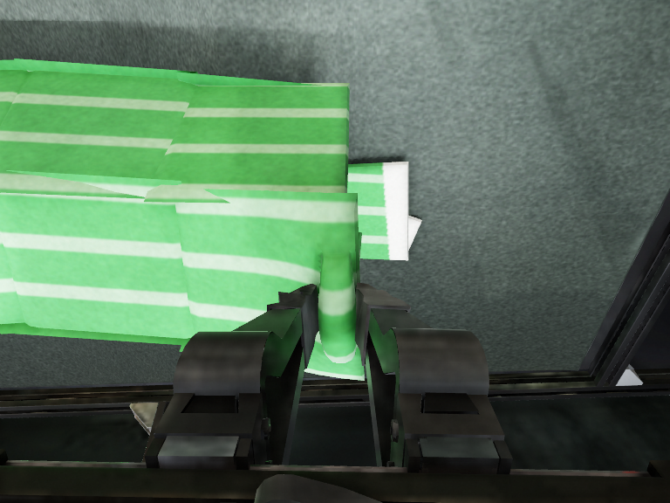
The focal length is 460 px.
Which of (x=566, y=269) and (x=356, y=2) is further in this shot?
(x=566, y=269)

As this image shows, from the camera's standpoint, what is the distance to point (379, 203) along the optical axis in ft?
1.08

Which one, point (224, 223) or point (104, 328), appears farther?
point (104, 328)

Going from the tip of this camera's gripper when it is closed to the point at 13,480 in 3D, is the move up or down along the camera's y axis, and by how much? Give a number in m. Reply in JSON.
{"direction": "down", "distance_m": 0.021}

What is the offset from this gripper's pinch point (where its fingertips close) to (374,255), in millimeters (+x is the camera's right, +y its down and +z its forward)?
(30, -15, 182)

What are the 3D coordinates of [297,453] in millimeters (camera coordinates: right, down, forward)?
(-35, 189, 433)

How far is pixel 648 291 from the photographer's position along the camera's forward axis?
1.277ft

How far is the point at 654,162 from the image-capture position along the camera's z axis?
329mm

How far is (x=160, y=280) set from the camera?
21.5 centimetres

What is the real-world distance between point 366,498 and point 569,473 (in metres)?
0.04

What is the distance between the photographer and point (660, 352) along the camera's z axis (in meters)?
0.47

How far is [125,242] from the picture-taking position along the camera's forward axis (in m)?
0.21

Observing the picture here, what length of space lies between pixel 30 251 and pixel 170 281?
0.214 ft

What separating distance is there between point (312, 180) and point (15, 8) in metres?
0.20

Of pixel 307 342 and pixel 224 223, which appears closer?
pixel 307 342

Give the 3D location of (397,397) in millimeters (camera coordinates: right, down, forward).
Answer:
(14, 32, 101)

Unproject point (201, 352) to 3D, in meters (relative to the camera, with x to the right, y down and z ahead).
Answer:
(-0.029, 0.022, 0.101)

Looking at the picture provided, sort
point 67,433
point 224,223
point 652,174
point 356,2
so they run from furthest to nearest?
point 67,433, point 652,174, point 356,2, point 224,223

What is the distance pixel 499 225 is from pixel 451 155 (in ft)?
0.25

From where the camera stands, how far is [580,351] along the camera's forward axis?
0.46m

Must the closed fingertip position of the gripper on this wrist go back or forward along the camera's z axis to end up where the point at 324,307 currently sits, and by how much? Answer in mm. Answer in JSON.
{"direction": "back", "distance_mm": 20}

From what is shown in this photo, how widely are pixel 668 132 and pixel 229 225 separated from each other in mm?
304

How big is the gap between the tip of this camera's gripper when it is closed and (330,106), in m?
0.10

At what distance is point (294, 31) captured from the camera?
266 mm

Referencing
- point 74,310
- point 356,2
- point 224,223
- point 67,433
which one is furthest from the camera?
point 67,433

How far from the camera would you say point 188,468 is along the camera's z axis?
0.09 metres
